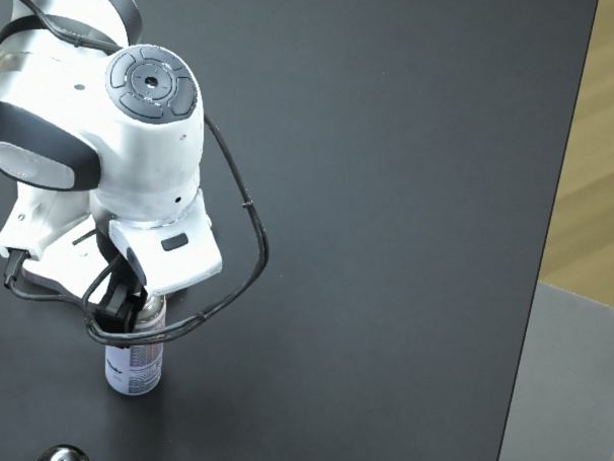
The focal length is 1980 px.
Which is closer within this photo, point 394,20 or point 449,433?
point 449,433

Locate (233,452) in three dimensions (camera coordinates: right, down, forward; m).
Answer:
(-0.068, 0.207, 1.837)

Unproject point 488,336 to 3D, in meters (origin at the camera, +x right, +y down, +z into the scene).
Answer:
(0.177, 0.104, 1.930)

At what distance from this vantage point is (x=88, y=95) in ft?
4.813

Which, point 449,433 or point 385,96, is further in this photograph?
point 385,96

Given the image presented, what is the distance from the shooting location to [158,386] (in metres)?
1.865

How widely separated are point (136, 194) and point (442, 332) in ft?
1.640

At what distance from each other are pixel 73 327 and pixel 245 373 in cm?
17.1

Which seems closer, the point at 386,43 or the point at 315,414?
the point at 315,414

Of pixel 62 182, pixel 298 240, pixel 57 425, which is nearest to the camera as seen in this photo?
pixel 62 182

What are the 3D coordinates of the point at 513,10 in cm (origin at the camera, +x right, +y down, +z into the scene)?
(22.4, -23.8, 214.7)

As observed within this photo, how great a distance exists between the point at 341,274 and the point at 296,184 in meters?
0.112

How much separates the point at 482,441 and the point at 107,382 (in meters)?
0.359

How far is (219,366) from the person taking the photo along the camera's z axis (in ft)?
6.178

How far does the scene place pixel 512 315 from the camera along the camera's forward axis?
6.381ft

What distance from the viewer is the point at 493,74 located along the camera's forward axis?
2.099 m

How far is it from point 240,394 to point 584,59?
0.555m

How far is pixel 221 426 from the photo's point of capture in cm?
185.0

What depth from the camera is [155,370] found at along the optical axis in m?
1.832

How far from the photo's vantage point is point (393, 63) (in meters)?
2.094

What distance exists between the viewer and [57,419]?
6.026 ft

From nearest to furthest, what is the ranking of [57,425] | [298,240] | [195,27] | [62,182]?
[62,182] → [57,425] → [298,240] → [195,27]

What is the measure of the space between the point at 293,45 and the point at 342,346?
363mm
